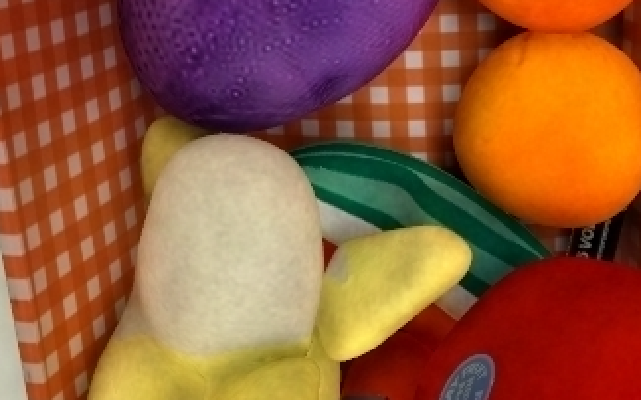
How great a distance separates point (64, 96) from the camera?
247 mm

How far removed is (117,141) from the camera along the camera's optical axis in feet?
0.886

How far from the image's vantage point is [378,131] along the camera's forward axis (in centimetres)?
30.7

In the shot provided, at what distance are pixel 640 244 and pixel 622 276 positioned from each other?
65 mm

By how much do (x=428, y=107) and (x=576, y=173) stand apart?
0.059 meters

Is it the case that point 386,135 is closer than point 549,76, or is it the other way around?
point 549,76

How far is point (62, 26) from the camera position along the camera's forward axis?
245 mm

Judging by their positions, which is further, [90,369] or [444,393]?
[90,369]

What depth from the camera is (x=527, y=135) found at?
26.1cm

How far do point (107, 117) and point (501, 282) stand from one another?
10.8cm

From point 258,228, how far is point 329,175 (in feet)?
0.161

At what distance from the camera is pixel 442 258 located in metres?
0.241

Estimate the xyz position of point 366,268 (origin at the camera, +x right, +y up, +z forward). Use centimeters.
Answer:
(1.2, -1.7, 25.6)

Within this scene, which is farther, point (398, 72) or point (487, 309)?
point (398, 72)

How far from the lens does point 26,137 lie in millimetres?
233

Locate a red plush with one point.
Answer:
(556, 385)

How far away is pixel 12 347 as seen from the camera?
356mm

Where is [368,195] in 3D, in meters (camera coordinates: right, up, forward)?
(0.013, 0.001, 0.272)
